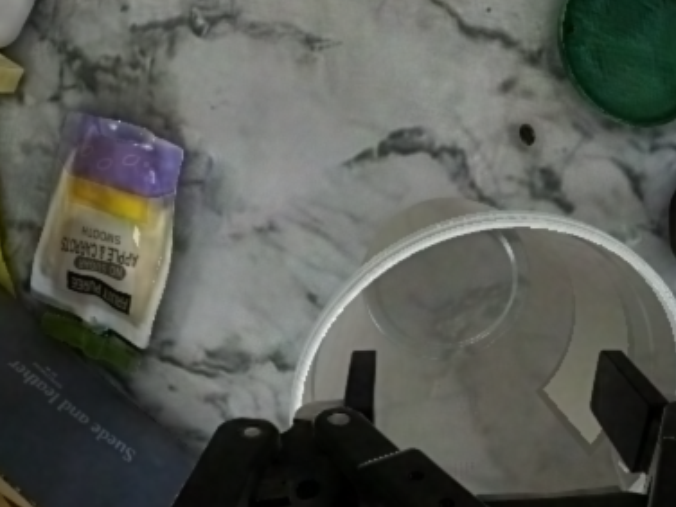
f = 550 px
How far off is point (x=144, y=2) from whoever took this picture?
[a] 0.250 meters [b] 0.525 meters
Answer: [a]
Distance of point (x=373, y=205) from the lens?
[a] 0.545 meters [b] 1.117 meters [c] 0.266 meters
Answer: [c]
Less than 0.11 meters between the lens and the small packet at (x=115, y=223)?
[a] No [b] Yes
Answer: [a]
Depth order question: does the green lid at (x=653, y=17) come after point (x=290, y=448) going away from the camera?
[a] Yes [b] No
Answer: [a]
